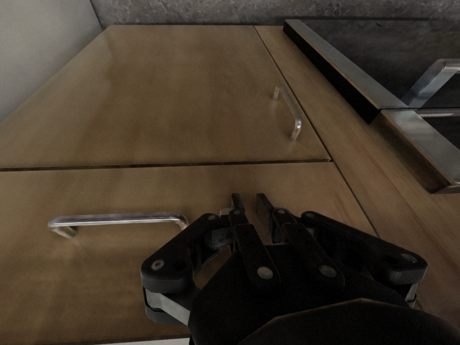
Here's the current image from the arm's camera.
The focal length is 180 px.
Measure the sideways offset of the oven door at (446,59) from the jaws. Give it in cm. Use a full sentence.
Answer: The left/right gap between the gripper fingers and the oven door at (446,59) measures 27.9 centimeters to the right.
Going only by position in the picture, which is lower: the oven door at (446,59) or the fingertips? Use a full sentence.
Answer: The fingertips are lower in the picture.
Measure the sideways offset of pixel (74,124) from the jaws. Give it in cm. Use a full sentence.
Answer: The left/right gap between the gripper fingers and pixel (74,124) measures 23.2 centimeters to the left.
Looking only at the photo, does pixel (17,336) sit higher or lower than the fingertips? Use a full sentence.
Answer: In the photo, pixel (17,336) appears lower than the fingertips.
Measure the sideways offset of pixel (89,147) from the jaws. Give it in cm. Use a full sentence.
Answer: The left/right gap between the gripper fingers and pixel (89,147) measures 19.1 centimeters to the left.
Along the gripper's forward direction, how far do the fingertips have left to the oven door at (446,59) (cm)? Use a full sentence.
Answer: Along the gripper's pointing direction, the oven door at (446,59) lies ahead of the fingertips by 9.7 centimeters.
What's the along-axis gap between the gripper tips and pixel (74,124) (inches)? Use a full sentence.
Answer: The axial distance from the jaws to pixel (74,124) is 4.4 inches.
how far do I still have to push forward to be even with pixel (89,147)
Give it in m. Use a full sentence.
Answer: Along the tool axis, pixel (89,147) sits beyond the tool tip by 0.075 meters.
